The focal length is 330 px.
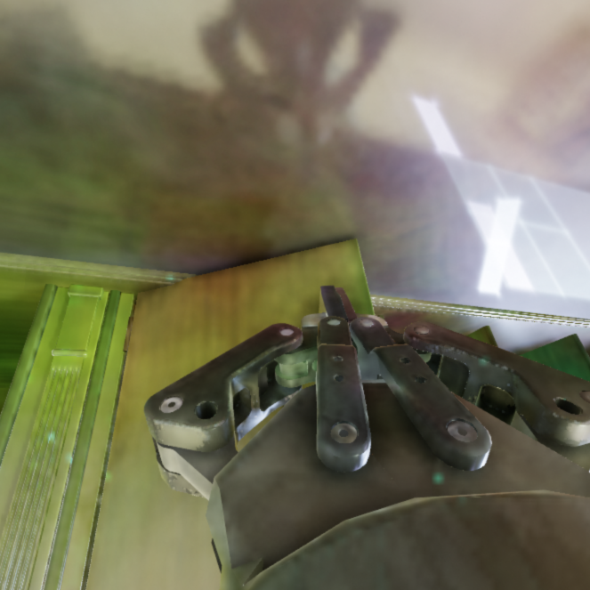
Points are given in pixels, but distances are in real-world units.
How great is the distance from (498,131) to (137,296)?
0.22 meters

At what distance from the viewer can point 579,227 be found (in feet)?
0.70

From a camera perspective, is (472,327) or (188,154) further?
(472,327)

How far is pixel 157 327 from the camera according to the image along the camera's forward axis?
0.662 ft

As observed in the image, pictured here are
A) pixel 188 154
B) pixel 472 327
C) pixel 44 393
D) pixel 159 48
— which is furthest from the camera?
pixel 472 327

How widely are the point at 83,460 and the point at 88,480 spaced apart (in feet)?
0.03

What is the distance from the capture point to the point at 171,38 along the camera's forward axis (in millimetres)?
107

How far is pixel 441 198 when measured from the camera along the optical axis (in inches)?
7.12

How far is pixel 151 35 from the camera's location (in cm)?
10.6

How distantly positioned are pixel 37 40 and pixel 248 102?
0.226ft

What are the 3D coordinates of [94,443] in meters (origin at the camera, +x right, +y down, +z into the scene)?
(-0.108, 0.080, 0.169)

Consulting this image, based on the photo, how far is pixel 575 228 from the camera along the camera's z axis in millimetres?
214

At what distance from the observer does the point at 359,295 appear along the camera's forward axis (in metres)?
0.18

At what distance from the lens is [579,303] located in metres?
0.31

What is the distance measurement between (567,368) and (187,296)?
0.40 m

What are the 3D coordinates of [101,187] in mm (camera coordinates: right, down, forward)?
(-92, -51, 152)

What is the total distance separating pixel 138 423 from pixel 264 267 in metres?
0.11

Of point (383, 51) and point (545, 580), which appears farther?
point (383, 51)

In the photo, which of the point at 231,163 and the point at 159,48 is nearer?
the point at 159,48

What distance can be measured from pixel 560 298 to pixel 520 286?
57mm

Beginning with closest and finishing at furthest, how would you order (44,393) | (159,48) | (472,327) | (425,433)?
(425,433), (159,48), (44,393), (472,327)

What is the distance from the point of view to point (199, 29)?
0.348 feet

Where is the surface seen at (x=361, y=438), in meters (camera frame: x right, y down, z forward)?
(0.014, 0.030, 0.068)
